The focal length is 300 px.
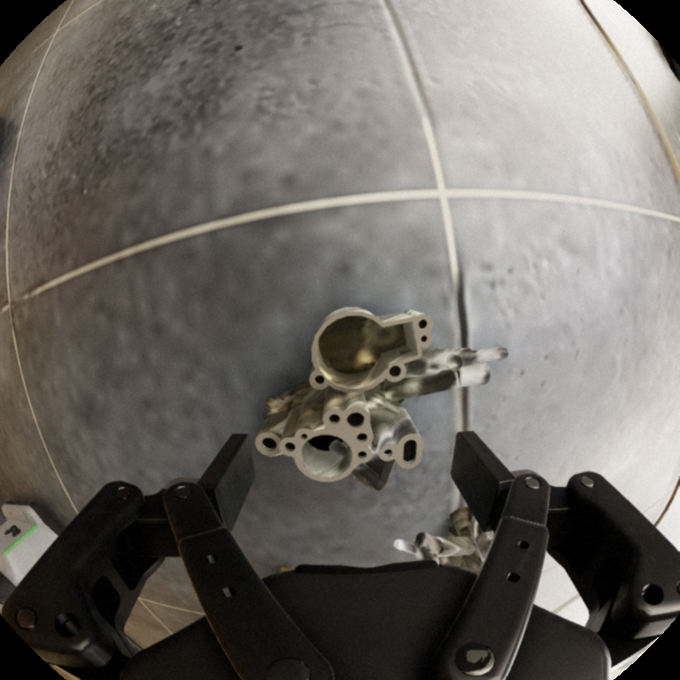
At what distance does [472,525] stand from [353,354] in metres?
0.17

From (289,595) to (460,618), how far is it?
3.0 cm

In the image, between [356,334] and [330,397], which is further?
[356,334]

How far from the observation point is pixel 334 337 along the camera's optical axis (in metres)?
0.16

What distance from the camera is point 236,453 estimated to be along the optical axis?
95 mm

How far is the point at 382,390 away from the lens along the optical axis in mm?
172

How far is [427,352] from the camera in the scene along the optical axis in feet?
0.47

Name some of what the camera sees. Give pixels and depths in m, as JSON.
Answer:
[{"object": "grey carburetor", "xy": [348, 437], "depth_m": 0.125}]

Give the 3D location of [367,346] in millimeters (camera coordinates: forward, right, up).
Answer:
(161, 15, -4)

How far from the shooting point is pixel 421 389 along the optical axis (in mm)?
150

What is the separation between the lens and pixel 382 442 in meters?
0.13

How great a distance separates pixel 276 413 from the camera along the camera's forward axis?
174mm

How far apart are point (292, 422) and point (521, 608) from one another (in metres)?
0.12

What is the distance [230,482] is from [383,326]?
0.297 feet

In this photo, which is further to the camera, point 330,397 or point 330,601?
point 330,397

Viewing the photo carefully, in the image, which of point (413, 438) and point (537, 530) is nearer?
point (537, 530)

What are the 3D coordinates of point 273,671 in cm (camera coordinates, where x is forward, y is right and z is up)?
(2.1, -0.9, -4.3)

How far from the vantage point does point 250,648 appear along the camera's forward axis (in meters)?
0.02
